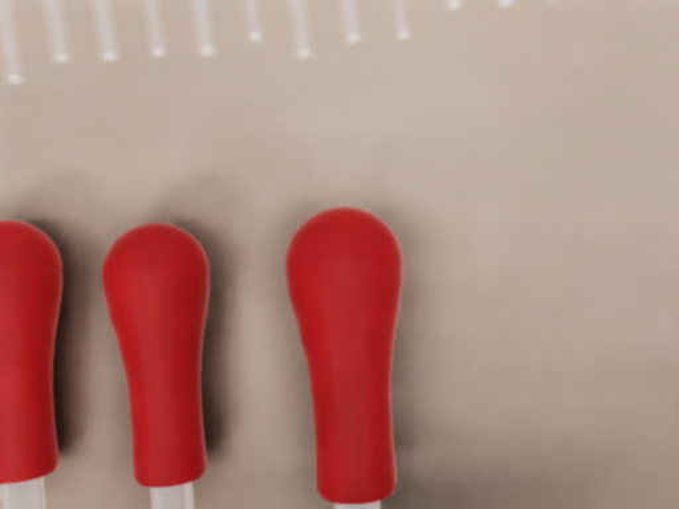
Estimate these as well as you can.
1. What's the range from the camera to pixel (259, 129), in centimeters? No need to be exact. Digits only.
12
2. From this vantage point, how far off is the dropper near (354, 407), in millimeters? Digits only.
94
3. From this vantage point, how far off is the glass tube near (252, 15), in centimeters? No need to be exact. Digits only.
11
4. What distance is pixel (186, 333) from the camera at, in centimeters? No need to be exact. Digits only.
11
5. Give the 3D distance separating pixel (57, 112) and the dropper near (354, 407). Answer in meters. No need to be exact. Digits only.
0.07
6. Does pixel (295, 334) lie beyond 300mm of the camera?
no
